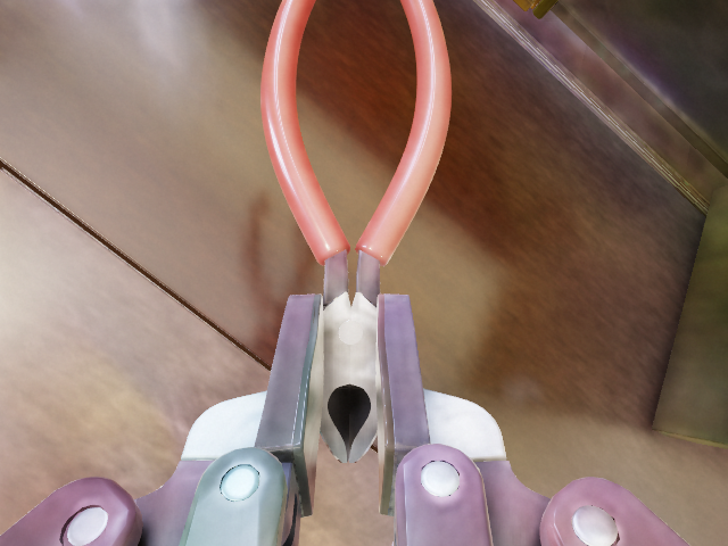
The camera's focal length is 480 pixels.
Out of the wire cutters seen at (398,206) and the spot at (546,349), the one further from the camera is the spot at (546,349).
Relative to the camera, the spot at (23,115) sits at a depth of 19.9 centimeters.
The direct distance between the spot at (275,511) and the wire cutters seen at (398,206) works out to 7.1 centimeters.
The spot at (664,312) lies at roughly 27.0 centimeters from the camera.
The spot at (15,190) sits 19.4 centimeters from the camera.
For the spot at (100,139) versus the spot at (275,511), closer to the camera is the spot at (275,511).
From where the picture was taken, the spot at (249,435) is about 7.5 centimeters away.
